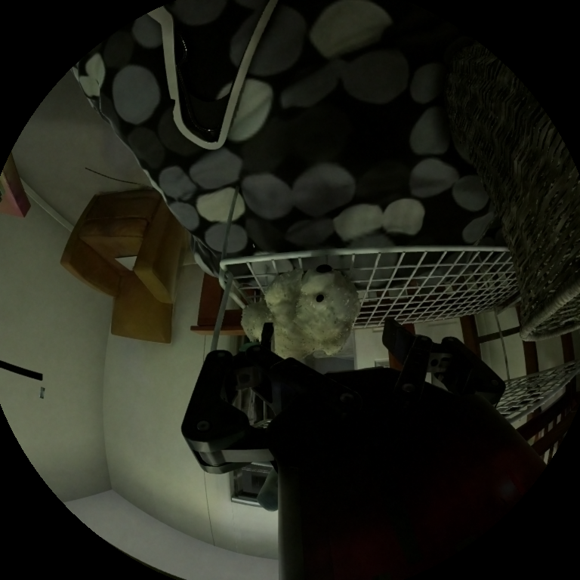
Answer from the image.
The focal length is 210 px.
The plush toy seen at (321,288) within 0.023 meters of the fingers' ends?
No
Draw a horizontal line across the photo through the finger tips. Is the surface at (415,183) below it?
No.
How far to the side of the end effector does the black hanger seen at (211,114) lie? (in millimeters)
Approximately 119 millimeters to the left.
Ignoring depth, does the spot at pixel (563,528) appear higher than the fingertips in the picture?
No.
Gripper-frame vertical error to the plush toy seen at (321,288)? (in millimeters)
The up/down offset of the plush toy seen at (321,288) from the tool axis, in the gripper's own frame, is 25 millimeters up.
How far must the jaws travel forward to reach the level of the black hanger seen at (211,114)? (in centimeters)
The black hanger seen at (211,114) is 6.7 centimeters ahead.
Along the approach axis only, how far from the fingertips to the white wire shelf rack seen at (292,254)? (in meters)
0.054 meters from the fingertips.
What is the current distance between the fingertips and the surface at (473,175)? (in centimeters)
Roughly 34.0 centimeters.
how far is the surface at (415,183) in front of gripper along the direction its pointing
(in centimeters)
That'd be 14.4 centimeters.
